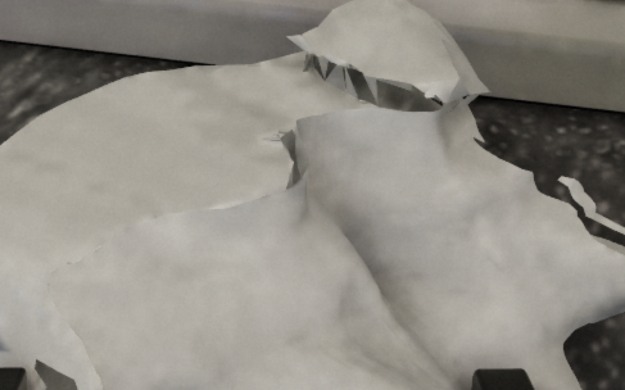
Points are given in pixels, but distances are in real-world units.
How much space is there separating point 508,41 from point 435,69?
6.7 centimetres

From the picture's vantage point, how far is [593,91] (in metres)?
0.24

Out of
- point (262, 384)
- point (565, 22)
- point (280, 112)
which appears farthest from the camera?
point (565, 22)

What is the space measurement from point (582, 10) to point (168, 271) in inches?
4.61

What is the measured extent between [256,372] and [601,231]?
10.3cm

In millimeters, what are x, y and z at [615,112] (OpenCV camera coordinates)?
(63, -17, 242)

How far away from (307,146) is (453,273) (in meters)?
0.03

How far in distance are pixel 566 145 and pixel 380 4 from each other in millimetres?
72

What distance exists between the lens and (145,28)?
9.36 inches

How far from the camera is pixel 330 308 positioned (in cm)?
15.3

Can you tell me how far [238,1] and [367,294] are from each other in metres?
0.09

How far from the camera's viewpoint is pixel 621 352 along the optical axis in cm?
21.2

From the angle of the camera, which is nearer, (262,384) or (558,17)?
(262,384)

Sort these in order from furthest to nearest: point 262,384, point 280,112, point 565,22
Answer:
point 565,22
point 280,112
point 262,384

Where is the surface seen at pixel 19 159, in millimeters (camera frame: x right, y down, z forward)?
(-45, -5, 171)

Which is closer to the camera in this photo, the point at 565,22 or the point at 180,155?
the point at 180,155

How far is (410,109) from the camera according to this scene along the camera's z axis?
193 millimetres

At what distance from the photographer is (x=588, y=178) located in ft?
0.77

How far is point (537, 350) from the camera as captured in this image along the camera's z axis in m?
0.17

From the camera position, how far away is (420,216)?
6.72 inches

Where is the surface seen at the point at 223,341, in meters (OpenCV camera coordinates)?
(-0.012, 0.019, 0.147)

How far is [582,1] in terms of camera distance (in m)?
0.23
